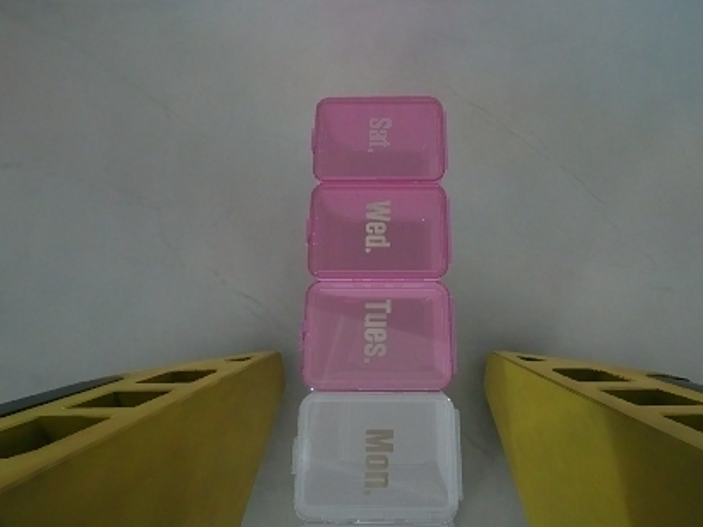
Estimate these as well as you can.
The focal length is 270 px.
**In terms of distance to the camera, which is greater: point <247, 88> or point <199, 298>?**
point <247, 88>

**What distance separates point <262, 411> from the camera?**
2.8 in

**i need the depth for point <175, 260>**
4.3 in

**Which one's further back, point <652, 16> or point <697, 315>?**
point <652, 16>

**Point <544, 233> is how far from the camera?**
3.6 in

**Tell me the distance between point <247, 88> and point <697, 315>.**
7.4 in

